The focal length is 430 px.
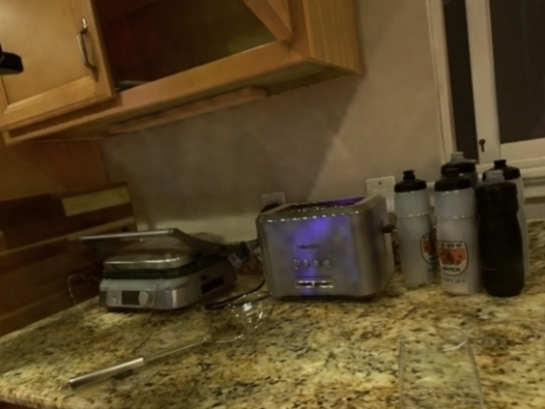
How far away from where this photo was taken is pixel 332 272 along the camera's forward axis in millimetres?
852

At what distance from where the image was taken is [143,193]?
4.575 feet

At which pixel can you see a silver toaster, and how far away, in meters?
(359, 237), 0.818 meters

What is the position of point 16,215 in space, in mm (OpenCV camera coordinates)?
(-614, 27, 1038)

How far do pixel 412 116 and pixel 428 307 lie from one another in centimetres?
42.9

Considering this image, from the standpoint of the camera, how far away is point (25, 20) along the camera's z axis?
103.6cm

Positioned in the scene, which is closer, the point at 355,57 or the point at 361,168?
the point at 355,57

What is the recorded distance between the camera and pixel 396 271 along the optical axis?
3.318 ft

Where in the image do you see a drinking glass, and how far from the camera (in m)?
(445, 396), 0.397 m

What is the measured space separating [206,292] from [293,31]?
0.620 metres

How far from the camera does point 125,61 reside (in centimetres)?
132.0

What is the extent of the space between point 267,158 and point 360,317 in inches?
20.95

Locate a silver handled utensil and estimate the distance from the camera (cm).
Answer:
(134,362), 71.5 cm

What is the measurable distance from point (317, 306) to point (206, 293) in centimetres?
30.3

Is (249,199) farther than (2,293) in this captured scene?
Yes

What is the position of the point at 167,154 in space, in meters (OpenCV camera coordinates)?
(-0.318, -0.150, 1.316)

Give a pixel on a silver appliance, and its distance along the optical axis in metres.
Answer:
(155,267), 1.013 metres

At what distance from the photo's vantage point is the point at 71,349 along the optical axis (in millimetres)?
872

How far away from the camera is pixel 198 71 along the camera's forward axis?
84.5 centimetres

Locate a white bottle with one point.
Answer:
[450,221]

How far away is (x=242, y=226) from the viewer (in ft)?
4.038

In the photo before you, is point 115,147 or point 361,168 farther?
point 115,147
